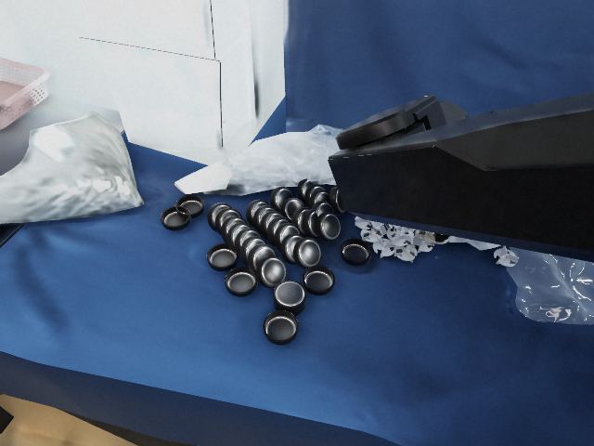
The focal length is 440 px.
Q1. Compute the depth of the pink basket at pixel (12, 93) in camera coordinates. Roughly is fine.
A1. 115 centimetres

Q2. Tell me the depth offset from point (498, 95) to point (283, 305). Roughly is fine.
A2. -14 centimetres

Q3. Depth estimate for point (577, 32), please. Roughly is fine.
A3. 75 centimetres

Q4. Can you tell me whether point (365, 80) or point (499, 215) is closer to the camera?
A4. point (499, 215)

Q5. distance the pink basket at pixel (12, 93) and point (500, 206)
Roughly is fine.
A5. 128 centimetres

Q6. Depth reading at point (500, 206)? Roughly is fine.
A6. 26 centimetres

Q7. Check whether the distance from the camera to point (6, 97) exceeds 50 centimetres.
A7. yes

